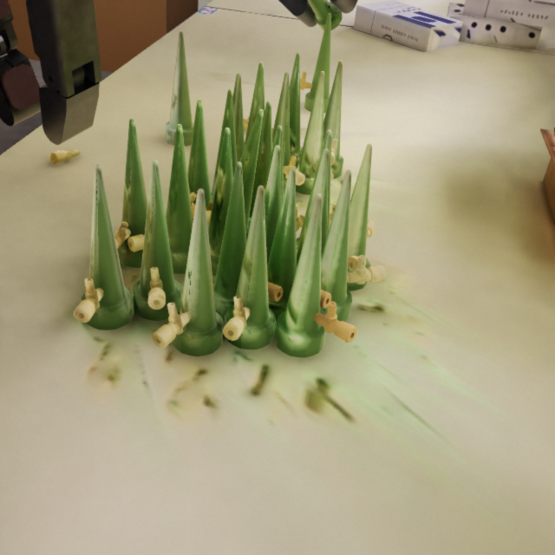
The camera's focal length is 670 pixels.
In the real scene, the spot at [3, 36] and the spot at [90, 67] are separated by 3.8 in, point to point.
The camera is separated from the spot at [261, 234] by 14.2 in.
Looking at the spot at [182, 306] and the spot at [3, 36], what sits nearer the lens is the spot at [182, 306].
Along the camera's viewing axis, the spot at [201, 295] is 14.5 in out.
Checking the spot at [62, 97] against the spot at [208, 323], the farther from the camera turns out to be the spot at [62, 97].
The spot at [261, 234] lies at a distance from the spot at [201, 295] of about 1.9 in.
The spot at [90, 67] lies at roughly 19.2 in from the camera.
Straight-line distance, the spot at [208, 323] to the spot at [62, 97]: 8.7 in.
